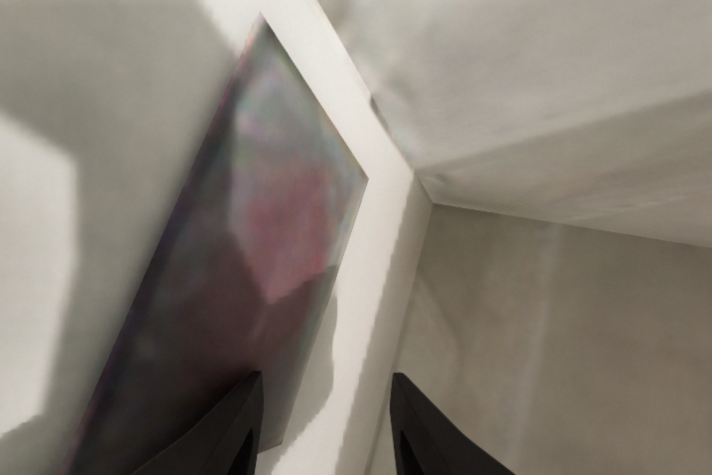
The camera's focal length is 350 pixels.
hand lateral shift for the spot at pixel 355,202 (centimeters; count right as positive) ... 1.1
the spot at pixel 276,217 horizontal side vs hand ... left
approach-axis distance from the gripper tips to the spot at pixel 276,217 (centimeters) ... 1.0
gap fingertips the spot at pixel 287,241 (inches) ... 1.8
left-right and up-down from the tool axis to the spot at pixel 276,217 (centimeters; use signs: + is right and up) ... (-1.4, 5.0)
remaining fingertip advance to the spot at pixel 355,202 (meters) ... 0.057
